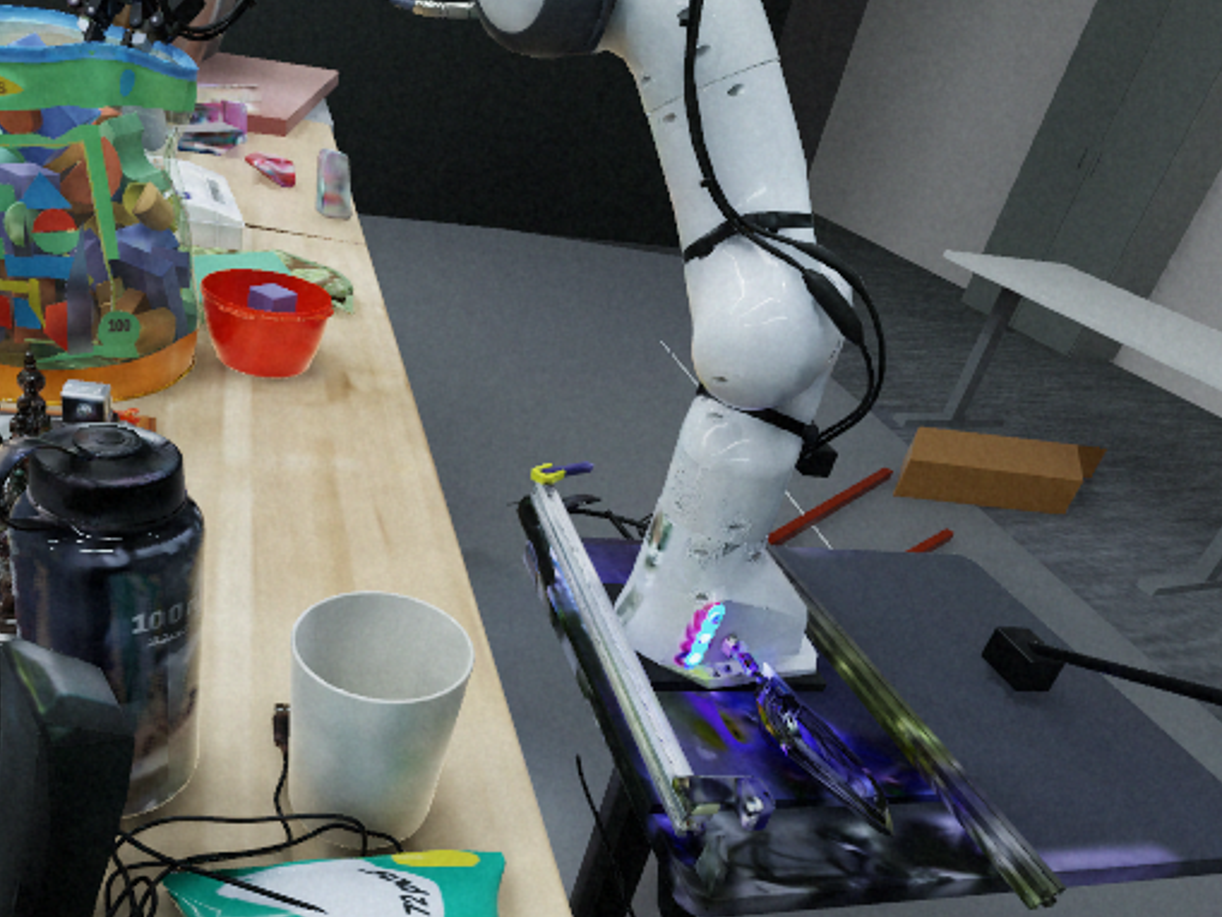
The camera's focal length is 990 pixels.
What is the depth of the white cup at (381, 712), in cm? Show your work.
True size ≈ 9.0 cm
Edges: (290, 688), (453, 731)
Size in the image = √((453 - 290)² + (731 - 688)²) = 169 px
Distance from the camera = focal length · true size / size in the image = 990 · 9.0 / 169 = 52.7 cm
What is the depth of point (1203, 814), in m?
0.994
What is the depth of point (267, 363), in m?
1.063
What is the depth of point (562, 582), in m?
1.101
